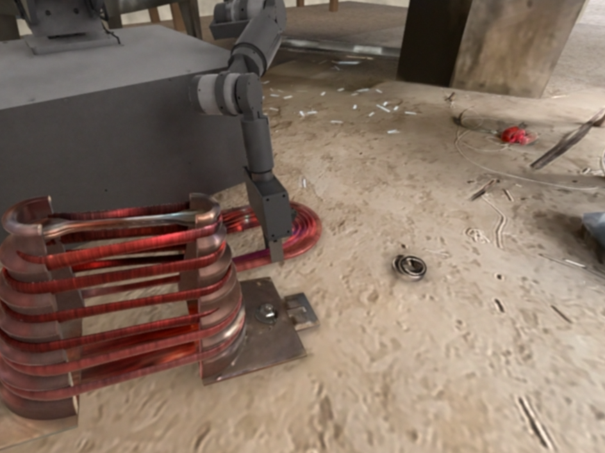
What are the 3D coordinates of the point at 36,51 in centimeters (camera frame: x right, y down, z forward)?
(-57.7, -37.9, 69.0)

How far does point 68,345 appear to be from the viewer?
32.0 cm

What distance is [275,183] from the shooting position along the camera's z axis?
551 millimetres

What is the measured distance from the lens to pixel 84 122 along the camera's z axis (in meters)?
0.523

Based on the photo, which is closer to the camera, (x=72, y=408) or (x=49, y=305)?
(x=49, y=305)

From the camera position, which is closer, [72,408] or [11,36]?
[72,408]

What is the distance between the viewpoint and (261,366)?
456 millimetres

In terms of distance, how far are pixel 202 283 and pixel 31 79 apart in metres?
0.522

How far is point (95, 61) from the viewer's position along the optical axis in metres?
0.653

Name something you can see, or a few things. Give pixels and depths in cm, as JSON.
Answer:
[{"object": "small steel bearing", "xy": [412, 274], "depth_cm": 62.8}]

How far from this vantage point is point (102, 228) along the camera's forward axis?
30.9 cm

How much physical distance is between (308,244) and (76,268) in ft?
1.350

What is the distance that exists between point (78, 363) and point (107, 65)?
57.0 centimetres

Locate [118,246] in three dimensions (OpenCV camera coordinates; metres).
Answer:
(-0.173, 0.018, 0.302)

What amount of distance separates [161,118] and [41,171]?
0.212m

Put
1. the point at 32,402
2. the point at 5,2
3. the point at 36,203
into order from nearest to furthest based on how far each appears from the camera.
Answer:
the point at 36,203 < the point at 32,402 < the point at 5,2

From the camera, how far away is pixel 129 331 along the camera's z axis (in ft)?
1.138

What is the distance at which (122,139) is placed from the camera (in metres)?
0.573
